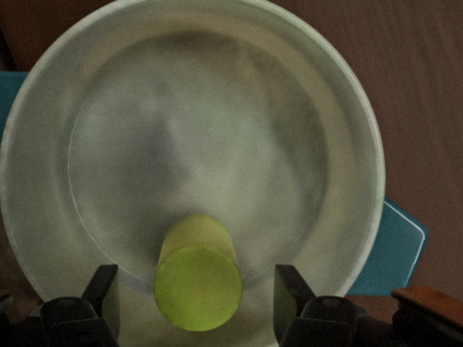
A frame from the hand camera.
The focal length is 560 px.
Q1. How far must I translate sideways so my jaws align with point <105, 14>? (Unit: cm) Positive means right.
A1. -2.8

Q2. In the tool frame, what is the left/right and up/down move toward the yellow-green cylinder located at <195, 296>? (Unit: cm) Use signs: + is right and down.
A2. 0.0, 0.3

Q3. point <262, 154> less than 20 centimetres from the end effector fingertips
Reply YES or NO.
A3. YES

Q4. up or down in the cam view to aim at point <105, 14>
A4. up

